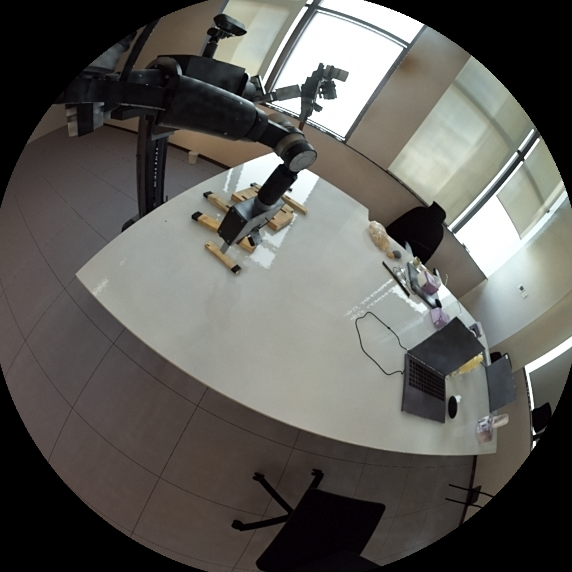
[request] please estimate depth for the wooden bar at [233, 264]
I need it in metres.
[reply] around 0.553 metres
[request] How far is it from the wooden bar at [233, 264] over to the spot at pixel [456, 355]? I need it in metres.
[reply] around 0.914 metres
[request] Tell me how far into the scene the open laptop at [419, 393] sits, measured from the camera. I need it in metres.
[reply] around 0.556 metres
